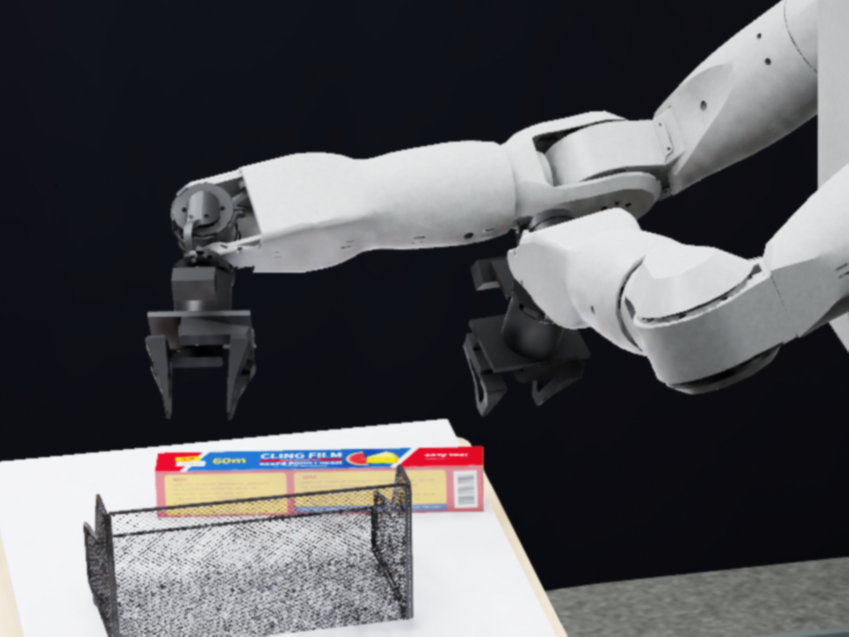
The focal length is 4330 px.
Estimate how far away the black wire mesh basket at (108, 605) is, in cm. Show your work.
Actual size ≈ 32.4 cm
Opposite edges: (87, 574), (412, 542)
Size in pixels = √((412 - 87)² + (574 - 542)²) = 327 px
Distance = focal length × actual size / size in pixels = 4330 × 32.4 / 327 = 429.0 cm
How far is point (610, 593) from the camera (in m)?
5.841
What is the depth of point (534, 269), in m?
4.015
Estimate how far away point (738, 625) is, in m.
5.728
